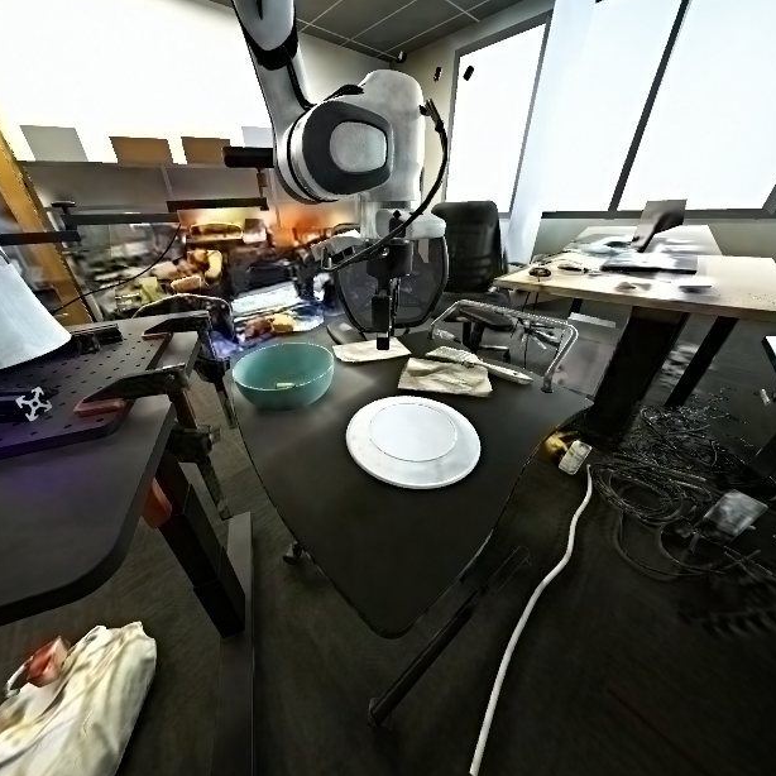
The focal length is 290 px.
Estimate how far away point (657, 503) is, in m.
1.066
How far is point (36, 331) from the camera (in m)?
0.335
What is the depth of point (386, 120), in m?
0.336
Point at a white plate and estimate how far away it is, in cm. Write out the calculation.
Position in the image: (394, 440)
Endpoints: (346, 442), (479, 442)
Apparent span = 479 - 346 = 133 px
Physical span ≈ 18.7 cm
Depth = focal length × physical span / apparent span = 290 × 18.7 / 133 = 40.8 cm
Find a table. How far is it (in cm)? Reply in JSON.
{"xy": [406, 680], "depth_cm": 62.6}
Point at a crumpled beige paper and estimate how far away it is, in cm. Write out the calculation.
Position in the image: (436, 379)
Endpoints: (402, 372), (490, 381)
Apparent span = √((490 - 402)² + (381 - 372)²) = 88 px
Physical span ≈ 15.9 cm
Depth = focal length × physical span / apparent span = 290 × 15.9 / 88 = 52.4 cm
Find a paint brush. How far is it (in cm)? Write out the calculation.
Position in the image: (465, 359)
Endpoints: (433, 350), (533, 379)
Apparent span = √((533 - 433)² + (379 - 350)²) = 104 px
Physical span ≈ 20.1 cm
Depth = focal length × physical span / apparent span = 290 × 20.1 / 104 = 56.0 cm
